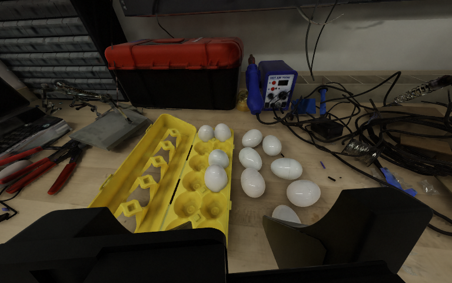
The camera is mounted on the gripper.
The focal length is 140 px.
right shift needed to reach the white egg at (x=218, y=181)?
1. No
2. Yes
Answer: 1
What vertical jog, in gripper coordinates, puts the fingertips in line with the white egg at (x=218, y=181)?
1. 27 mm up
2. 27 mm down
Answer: 2
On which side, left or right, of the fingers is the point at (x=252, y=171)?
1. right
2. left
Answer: 1
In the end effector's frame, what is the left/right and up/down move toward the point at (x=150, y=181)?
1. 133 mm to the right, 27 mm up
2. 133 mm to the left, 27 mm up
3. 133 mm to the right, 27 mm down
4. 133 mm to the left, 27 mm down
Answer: 4
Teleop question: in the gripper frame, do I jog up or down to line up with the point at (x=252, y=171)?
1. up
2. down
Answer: 2
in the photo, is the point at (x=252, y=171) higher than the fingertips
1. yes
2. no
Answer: 1
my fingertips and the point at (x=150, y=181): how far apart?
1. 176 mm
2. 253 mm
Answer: 1
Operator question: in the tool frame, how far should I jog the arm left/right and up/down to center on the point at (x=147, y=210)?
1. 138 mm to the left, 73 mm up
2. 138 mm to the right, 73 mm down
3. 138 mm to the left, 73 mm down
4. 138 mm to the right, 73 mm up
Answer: 3
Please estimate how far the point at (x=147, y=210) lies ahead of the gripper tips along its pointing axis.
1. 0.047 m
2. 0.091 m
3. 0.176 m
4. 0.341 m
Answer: 2
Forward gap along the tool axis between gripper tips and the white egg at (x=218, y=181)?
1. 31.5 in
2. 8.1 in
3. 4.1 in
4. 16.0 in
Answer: 3
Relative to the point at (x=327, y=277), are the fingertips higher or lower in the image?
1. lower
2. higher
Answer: 2
